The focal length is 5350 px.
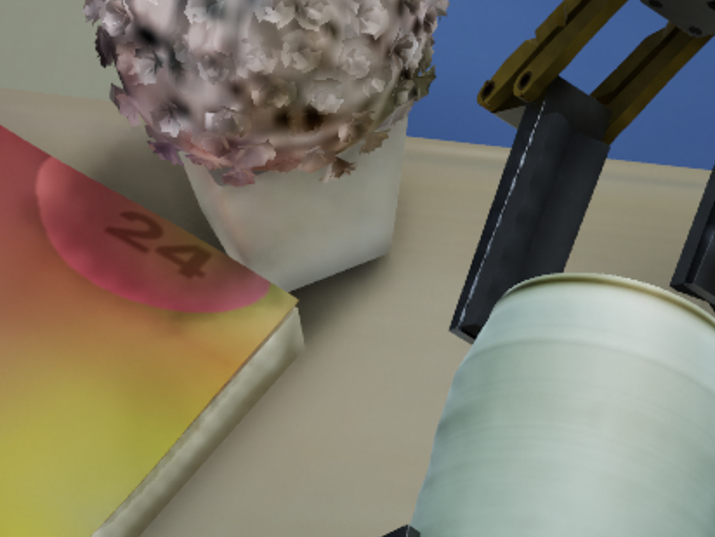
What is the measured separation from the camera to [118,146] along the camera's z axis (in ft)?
6.567

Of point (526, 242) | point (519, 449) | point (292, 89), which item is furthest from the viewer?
point (292, 89)

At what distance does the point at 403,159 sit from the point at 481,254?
1.688 feet

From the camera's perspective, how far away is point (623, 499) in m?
1.267

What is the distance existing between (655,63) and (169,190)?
511 millimetres

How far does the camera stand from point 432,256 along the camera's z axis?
1957mm

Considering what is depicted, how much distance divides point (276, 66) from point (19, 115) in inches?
8.05

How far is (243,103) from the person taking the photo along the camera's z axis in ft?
6.052

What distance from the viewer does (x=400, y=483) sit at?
6.198 ft

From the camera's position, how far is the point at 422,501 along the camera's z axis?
1290 millimetres

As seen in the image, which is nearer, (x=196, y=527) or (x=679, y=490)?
(x=679, y=490)

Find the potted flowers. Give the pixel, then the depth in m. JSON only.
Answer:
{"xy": [262, 35], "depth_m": 1.833}

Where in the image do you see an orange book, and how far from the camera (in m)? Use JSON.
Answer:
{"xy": [84, 343], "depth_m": 1.910}

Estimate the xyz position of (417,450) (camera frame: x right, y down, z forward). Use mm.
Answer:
(21, 65, 1898)

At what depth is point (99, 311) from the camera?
1.916 m

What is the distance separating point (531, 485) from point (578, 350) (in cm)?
3.9

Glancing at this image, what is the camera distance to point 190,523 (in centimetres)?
188.3

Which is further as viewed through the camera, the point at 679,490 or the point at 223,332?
the point at 223,332

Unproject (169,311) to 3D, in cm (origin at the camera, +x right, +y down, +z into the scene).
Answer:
(-6.7, 1.6, 191.2)
